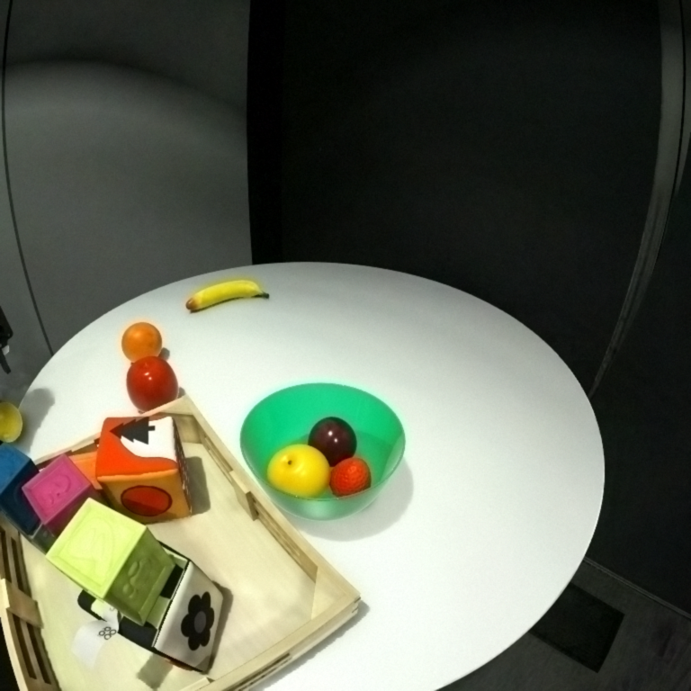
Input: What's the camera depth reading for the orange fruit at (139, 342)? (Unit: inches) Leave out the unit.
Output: 19.6
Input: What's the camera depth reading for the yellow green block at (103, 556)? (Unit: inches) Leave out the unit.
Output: 5.7
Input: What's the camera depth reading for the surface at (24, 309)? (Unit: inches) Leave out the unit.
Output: 36.5
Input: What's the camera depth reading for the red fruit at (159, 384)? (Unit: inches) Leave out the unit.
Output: 16.3
